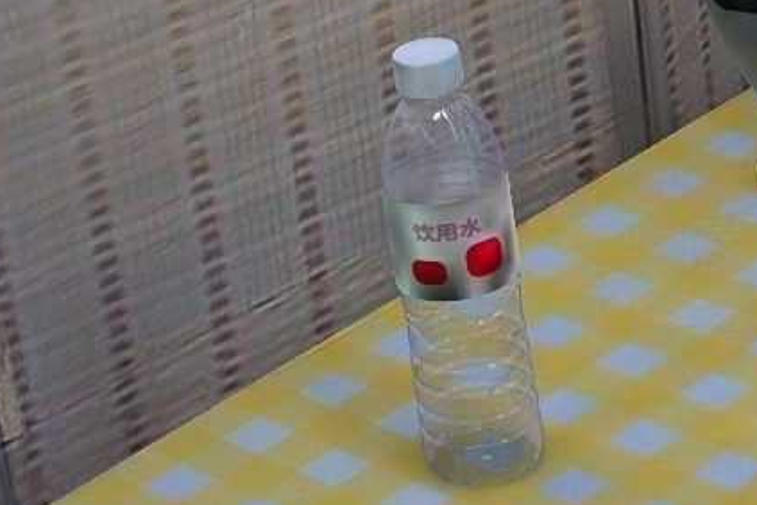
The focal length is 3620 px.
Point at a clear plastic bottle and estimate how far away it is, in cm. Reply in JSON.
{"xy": [471, 419], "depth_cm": 177.1}
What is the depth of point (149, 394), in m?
2.060
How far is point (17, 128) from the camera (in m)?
1.949
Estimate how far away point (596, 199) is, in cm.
204.8
